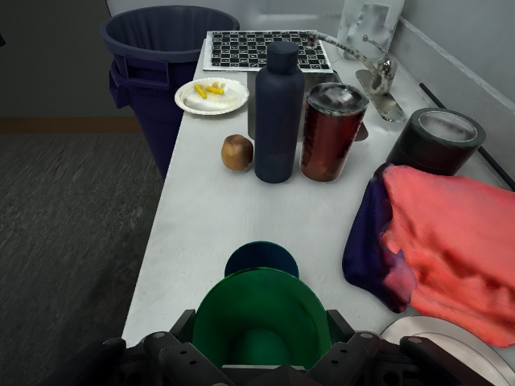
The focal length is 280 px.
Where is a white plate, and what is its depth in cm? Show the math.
Location: (212, 107)
Opposite edges: (174, 96), (249, 96)
Apparent size = 249 - 174 = 75 px
Real size ≈ 17.7 cm
Depth = focal length * real size / apparent size = 280 * 17.7 / 75 = 66.1 cm
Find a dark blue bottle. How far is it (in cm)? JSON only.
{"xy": [288, 97], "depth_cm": 37.2}
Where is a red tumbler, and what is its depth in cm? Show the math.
Location: (329, 138)
Opposite edges: (302, 139), (351, 147)
Apparent size = sqrt((351 - 302)^2 + (147 - 139)^2) = 50 px
Real size ≈ 8.1 cm
Depth = focal length * real size / apparent size = 280 * 8.1 / 50 = 45.4 cm
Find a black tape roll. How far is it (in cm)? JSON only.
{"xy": [426, 126], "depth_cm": 50.1}
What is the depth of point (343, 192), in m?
0.48
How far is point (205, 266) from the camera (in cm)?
38.5
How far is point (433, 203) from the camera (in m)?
0.42
